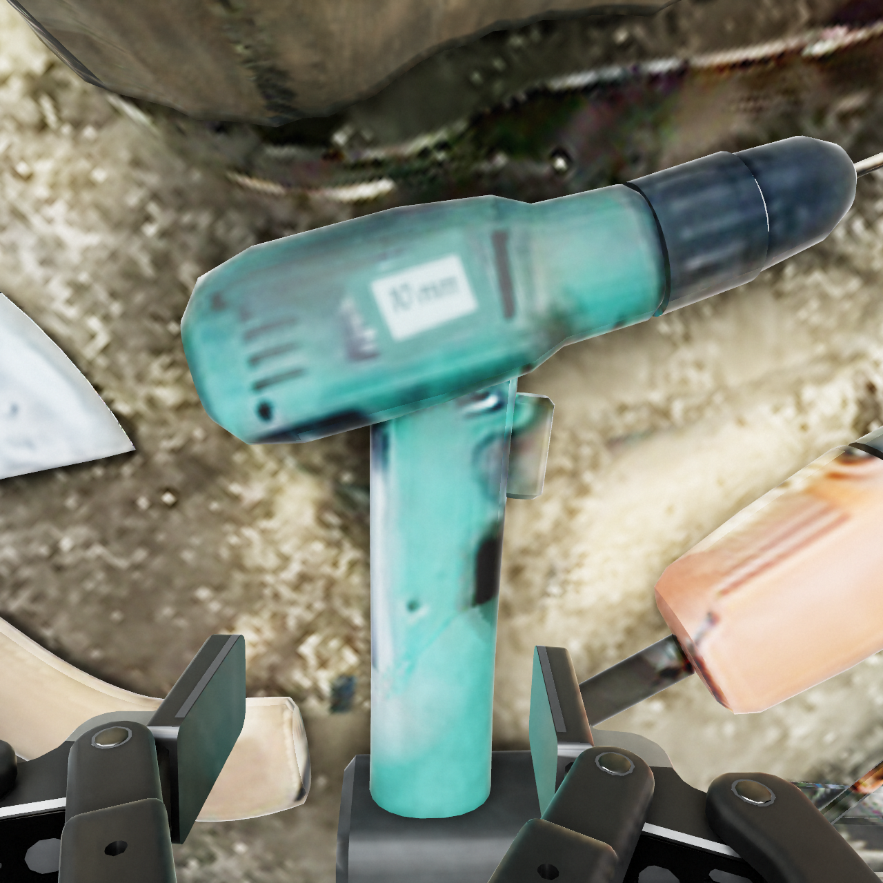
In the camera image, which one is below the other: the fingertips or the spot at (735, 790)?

the spot at (735, 790)

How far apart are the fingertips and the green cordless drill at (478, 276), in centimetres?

10.0cm

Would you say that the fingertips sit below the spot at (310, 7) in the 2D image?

yes

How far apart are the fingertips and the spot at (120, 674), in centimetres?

14.4cm

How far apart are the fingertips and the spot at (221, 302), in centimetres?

10.2cm

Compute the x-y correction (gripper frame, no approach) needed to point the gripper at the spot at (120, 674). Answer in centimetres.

left by 10.4cm / down by 4.8cm

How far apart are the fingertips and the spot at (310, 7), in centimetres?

14.1cm

